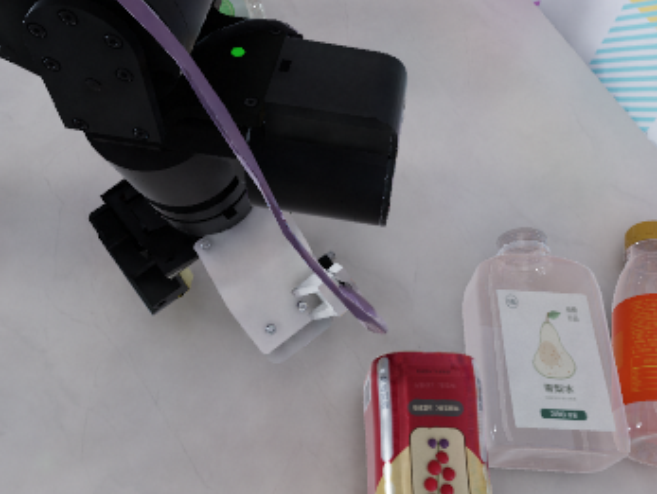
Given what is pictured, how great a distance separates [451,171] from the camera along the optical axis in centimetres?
53.5

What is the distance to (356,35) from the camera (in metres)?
0.608

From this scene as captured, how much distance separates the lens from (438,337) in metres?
0.458

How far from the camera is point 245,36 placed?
0.835 ft

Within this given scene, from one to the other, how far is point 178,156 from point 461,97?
0.377m

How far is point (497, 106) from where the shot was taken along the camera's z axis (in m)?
0.577

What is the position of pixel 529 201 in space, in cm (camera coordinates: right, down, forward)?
(16.0, -3.6, 52.6)

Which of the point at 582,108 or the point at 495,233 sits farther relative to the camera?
the point at 582,108

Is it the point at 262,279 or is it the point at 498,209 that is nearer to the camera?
the point at 262,279

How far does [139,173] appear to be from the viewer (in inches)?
10.26

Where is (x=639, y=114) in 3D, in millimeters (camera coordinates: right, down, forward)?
(276, -118, 580)

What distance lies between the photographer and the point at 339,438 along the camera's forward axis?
41.7cm

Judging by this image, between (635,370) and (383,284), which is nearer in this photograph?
(635,370)

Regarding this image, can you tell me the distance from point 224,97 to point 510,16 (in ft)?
1.613

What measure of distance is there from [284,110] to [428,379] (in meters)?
0.193

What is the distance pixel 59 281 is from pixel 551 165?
0.387 m

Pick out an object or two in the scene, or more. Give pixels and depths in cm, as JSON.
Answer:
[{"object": "plastic bottle", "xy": [534, 341], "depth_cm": 40.2}]

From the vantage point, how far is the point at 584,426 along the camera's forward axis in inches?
14.87
